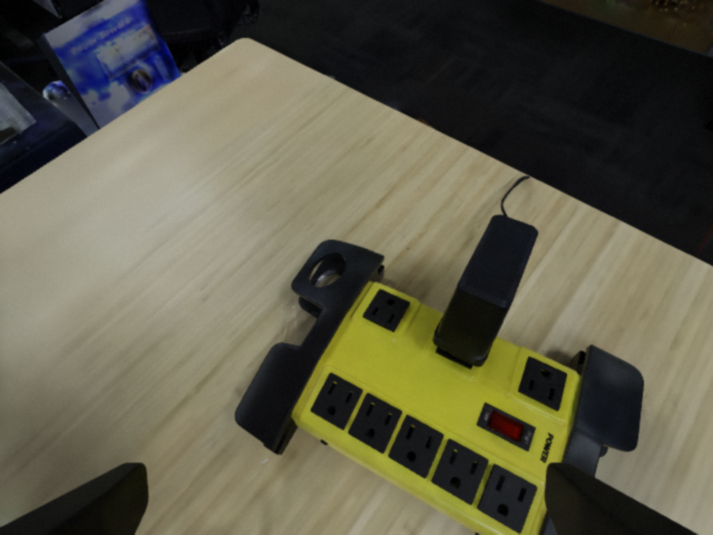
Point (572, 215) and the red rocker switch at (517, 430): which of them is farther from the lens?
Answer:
Farther: point (572, 215)
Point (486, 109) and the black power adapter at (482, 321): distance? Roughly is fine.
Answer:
About 165 centimeters, straight-line.
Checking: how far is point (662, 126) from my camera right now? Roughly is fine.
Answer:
Its depth is about 154 centimeters.
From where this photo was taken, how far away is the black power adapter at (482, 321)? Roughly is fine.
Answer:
About 23 centimeters from the camera.
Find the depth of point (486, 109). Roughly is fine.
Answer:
Around 166 centimeters.
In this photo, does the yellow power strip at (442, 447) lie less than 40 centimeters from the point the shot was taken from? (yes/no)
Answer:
Yes.
